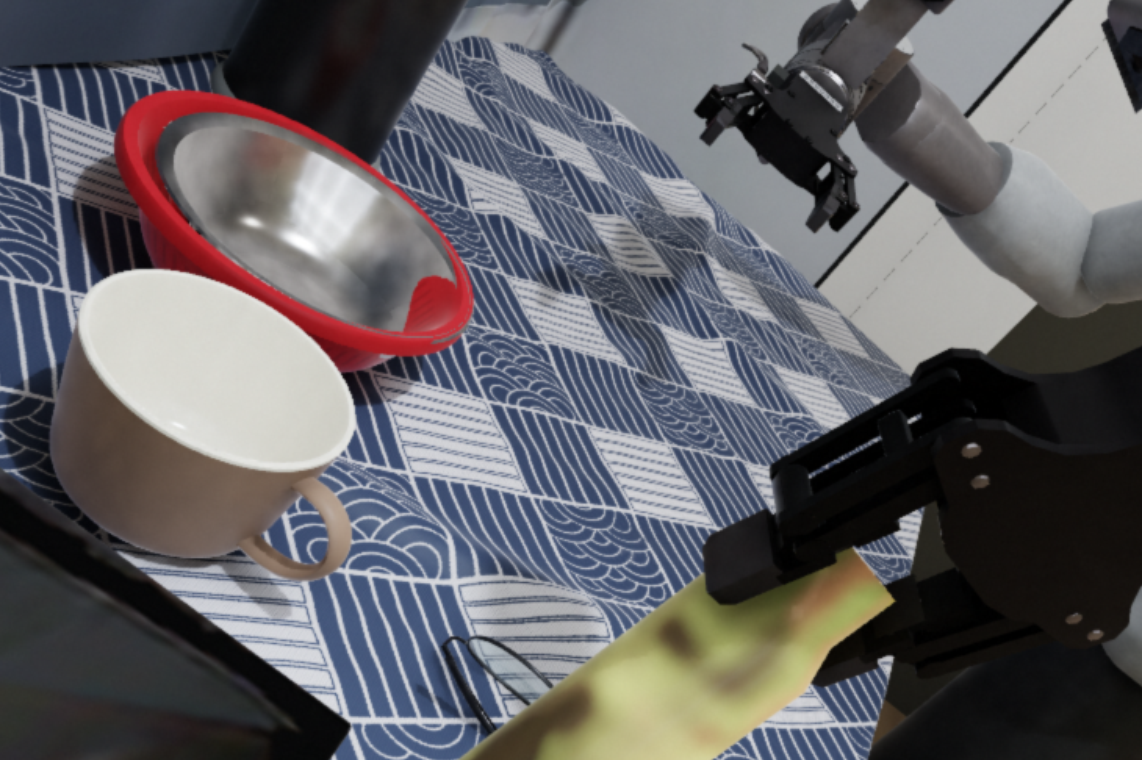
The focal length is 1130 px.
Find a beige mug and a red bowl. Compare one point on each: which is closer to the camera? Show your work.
Beige mug: at (182, 460), depth ≈ 37.9 cm
Red bowl: at (185, 252), depth ≈ 48.4 cm
Depths: 37.9 < 48.4
Answer: beige mug
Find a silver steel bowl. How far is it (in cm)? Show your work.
Position in the image: (221, 188)
Opposite edges: (161, 130), (414, 288)
Apparent size = sqrt((414 - 161)^2 + (288 - 130)^2) = 298 px
True size ≈ 15.2 cm
Depth = focal length * true size / apparent size = 1130 * 15.2 / 298 = 57.6 cm
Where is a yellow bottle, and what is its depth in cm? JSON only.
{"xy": [706, 688], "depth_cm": 27.4}
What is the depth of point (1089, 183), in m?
1.378
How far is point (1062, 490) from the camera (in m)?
0.239
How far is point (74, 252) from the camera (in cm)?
51.6
